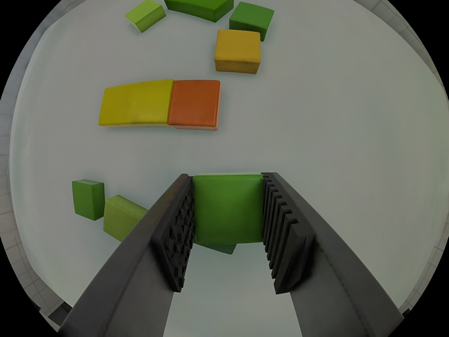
1. fingertips to the small yellow-orange block located at (235, 48), forward component along the approach axis only?
A) 40 mm
B) 182 mm
C) 387 mm
D) 85 mm
A
2. Which way is the small light green block located at (149, 10) from the fingertips, left or right, and how far?
A) 67 mm right
B) 67 mm left
B
3. does the small orange block located at (202, 110) fall within 40 mm of gripper tips
A) No
B) Yes
A
4. Tell me the up/down offset of the long yellow block located at (154, 109) relative to the end effector's line of sight in the wrist image.
A) 40 mm up
B) 40 mm down
A
5. Using the camera on my hand, how far up or down is the small yellow-orange block located at (235, 48) from where I point?
A) 80 mm down
B) 80 mm up
B
6. What is the lateral distance, with direction, from the gripper tips to the small yellow-orange block located at (235, 48)? Use millimetres.
5 mm right.
